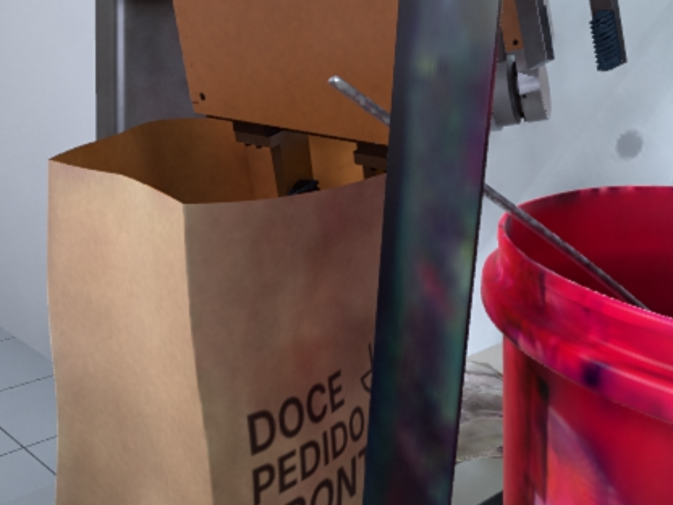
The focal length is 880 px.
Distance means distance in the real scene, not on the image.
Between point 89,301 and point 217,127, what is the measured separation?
0.561 feet

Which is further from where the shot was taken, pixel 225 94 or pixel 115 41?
pixel 115 41

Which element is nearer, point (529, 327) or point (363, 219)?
point (529, 327)

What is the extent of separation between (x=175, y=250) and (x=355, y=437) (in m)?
0.153

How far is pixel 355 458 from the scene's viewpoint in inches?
17.11

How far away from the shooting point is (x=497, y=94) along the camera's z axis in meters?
0.780

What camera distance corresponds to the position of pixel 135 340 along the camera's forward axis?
383mm

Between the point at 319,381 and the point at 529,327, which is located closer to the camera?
the point at 529,327

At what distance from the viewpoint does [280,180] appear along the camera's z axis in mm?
474

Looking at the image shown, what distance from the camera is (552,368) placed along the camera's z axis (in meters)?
0.256

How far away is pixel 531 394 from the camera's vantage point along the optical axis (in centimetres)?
28.3

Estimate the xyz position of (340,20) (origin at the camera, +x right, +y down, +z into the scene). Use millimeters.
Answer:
(2, -104, 390)

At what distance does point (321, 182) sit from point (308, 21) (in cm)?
12.1

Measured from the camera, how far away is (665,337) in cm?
23.0

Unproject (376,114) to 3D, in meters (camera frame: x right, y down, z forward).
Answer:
(0.012, -0.042, 0.263)

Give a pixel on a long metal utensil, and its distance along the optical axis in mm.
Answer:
[541, 229], 279 mm

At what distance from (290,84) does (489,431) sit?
29.0cm

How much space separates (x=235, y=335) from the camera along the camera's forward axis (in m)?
0.351
